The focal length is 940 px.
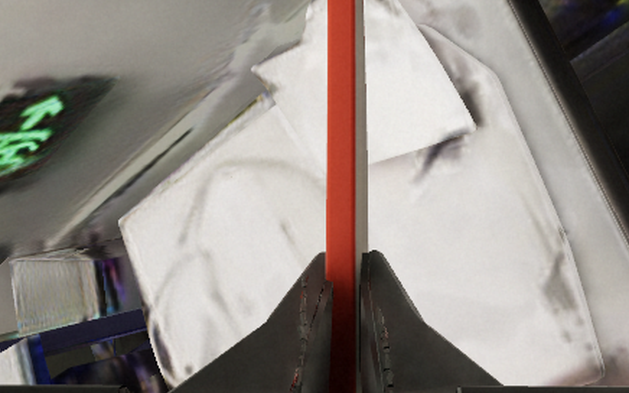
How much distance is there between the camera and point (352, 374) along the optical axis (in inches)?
4.99

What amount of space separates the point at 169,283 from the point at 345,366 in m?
0.786

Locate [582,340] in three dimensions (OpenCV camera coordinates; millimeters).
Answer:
(174, 93, 610)

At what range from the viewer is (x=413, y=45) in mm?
654

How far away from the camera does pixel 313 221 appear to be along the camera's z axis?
0.759 metres

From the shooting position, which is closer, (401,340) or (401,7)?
(401,340)

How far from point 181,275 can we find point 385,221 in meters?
0.257

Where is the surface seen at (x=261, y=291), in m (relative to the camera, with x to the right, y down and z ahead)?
(-0.045, 0.081, 0.811)

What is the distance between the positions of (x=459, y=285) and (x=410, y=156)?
0.100 m

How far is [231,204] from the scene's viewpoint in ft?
2.702

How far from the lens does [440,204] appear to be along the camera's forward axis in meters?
0.672

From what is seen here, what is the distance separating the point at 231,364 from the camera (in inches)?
3.76

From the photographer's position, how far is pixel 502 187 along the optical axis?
637 mm

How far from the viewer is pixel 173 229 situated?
88.3 cm

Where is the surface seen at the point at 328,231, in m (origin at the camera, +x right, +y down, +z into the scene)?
(0.002, 0.005, 0.130)

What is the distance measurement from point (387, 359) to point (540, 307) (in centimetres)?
55.4

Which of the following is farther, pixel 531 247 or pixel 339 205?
pixel 531 247

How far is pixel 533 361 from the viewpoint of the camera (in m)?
0.634

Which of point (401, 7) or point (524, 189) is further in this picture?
point (401, 7)

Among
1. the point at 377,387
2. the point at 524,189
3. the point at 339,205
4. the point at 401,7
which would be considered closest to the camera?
the point at 377,387

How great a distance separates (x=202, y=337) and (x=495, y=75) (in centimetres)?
38.9

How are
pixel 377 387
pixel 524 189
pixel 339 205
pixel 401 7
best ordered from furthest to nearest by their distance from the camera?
pixel 401 7, pixel 524 189, pixel 339 205, pixel 377 387
